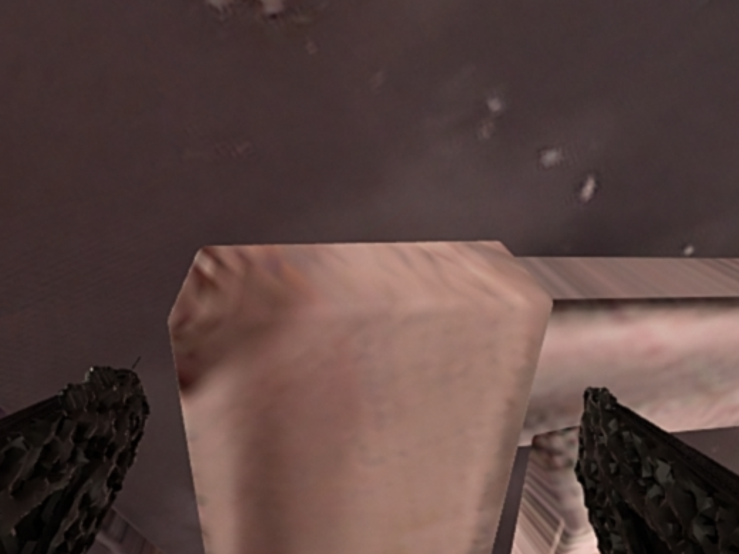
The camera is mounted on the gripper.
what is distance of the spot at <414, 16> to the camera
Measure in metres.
around 0.11 metres
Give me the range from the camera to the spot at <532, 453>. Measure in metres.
around 0.13 metres
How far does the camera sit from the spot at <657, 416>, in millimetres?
around 137 millimetres
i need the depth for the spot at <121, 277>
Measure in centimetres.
around 13 centimetres
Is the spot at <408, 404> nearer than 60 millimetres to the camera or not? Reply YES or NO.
NO
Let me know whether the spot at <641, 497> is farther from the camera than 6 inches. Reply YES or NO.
NO
